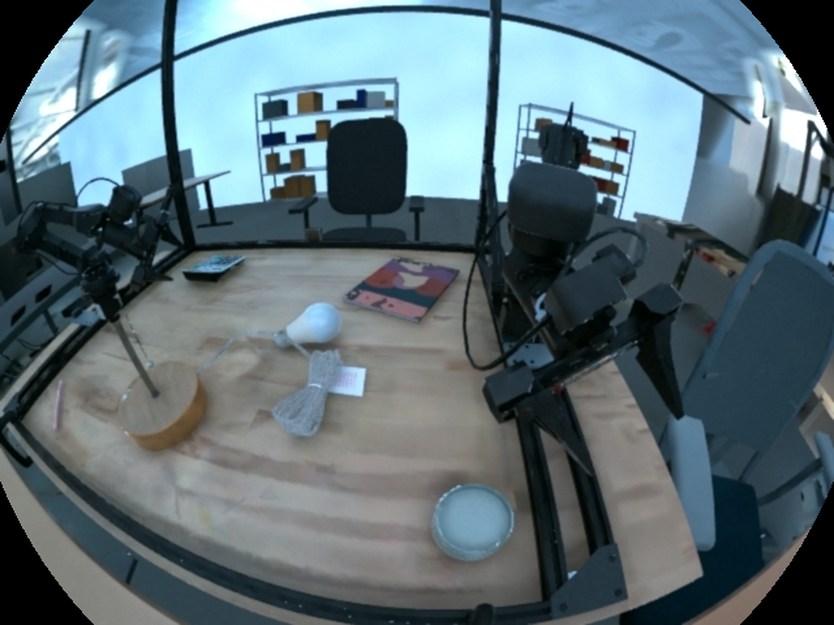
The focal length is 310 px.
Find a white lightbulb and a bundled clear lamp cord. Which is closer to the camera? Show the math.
White lightbulb: pixel (325, 315), depth: about 42.7 cm
Bundled clear lamp cord: pixel (314, 399), depth: about 31.9 cm
Depths: 31.9 < 42.7
Closer to the camera: bundled clear lamp cord
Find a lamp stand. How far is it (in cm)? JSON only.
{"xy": [175, 384], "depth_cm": 31.5}
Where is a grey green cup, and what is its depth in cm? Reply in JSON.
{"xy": [461, 531], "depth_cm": 20.7}
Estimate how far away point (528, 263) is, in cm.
26.3
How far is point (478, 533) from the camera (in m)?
0.205
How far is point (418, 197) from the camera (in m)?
1.520
